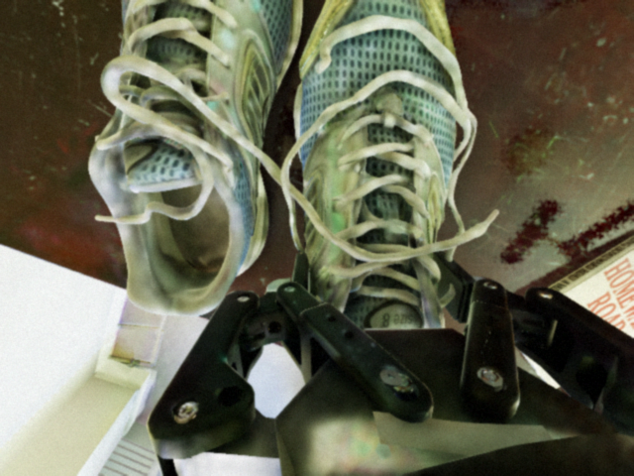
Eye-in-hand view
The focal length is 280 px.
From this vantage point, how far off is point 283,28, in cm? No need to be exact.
Roughly 16 centimeters from the viewpoint.
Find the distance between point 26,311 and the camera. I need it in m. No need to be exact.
0.68 meters, roughly.
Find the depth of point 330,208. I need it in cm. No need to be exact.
I'd estimate 13 centimeters.
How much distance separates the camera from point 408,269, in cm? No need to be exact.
It's about 14 centimeters away.
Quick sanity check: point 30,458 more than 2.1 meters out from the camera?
No
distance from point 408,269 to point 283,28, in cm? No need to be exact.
15 centimeters or so.
